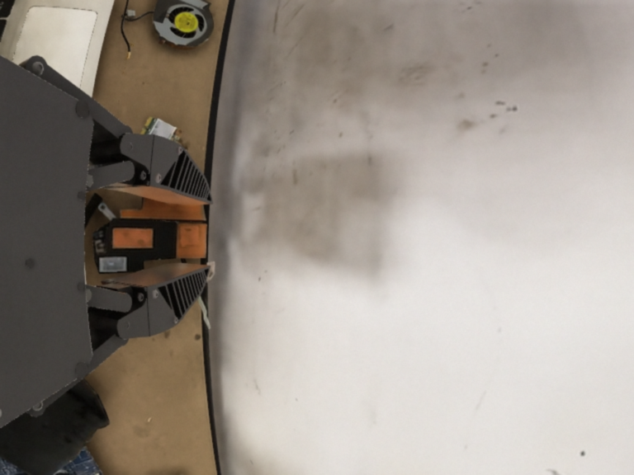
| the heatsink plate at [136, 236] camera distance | 16 centimeters |
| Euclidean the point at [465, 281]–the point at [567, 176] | 5 centimeters |
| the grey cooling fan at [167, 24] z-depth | 17 centimeters |
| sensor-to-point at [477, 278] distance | 10 centimeters |
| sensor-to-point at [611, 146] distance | 7 centimeters |
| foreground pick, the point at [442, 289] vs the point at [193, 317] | the point at [442, 289] |
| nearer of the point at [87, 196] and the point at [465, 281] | the point at [465, 281] |
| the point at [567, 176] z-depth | 8 centimeters |
